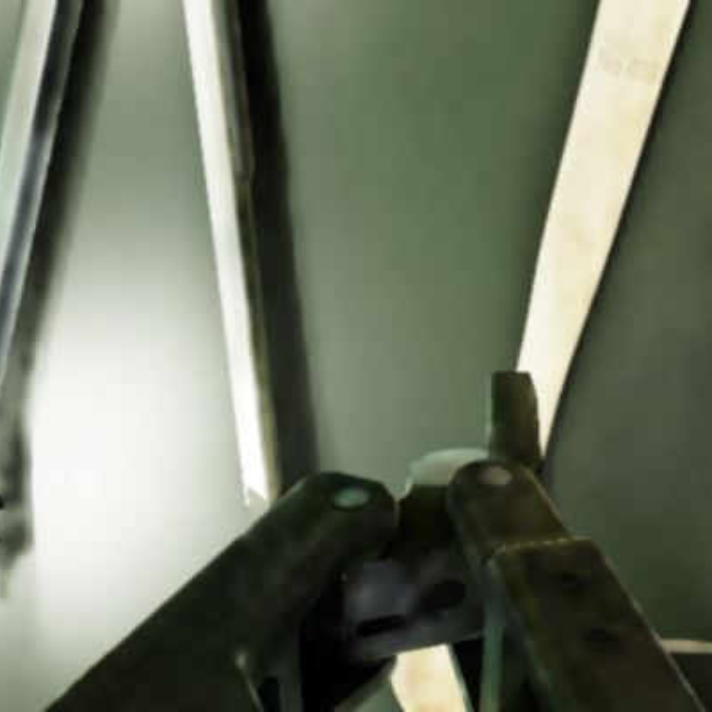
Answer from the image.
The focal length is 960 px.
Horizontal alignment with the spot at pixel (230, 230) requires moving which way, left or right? Left.
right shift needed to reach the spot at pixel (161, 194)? No.
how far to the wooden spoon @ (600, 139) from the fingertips Approximately 0.100 m.
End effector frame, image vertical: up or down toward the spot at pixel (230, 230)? Up.
